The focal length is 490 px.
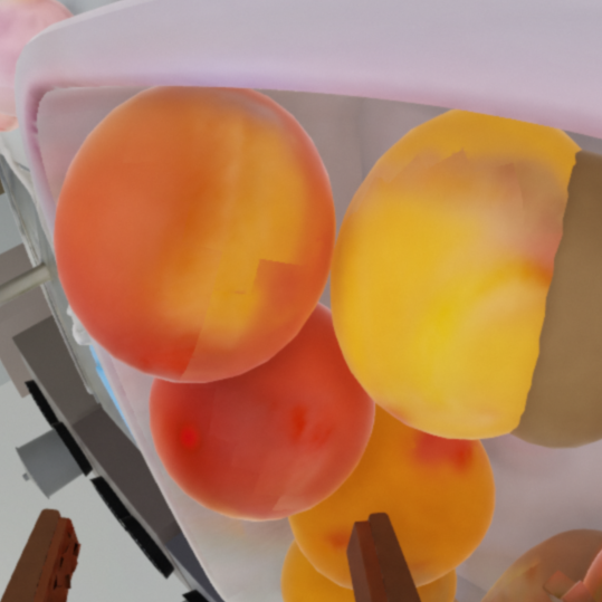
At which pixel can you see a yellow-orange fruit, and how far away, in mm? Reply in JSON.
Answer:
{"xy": [483, 215], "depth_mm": 66}

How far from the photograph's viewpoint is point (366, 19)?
2.8cm

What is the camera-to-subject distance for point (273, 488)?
95mm

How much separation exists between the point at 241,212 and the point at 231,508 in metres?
0.07

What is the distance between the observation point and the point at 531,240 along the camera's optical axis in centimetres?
6.4

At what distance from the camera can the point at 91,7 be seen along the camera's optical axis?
0.474 ft

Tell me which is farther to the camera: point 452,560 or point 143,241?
point 452,560

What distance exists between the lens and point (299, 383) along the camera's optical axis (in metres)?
0.10

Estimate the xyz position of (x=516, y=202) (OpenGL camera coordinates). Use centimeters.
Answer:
(3.1, 1.3, -6.5)

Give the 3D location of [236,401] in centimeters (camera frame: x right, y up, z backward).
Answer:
(-1.2, -1.9, -9.2)

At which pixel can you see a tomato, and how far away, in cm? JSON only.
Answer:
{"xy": [242, 218], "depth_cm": 6.7}

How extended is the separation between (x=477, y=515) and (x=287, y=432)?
69mm

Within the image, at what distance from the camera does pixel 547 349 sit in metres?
0.07

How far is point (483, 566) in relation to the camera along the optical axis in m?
0.19

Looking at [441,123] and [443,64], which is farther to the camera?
[441,123]

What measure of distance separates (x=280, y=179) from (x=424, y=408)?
0.142ft

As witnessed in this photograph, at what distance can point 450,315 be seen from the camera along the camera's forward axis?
0.07m

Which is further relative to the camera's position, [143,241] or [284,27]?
[143,241]

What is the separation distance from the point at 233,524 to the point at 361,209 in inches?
6.10
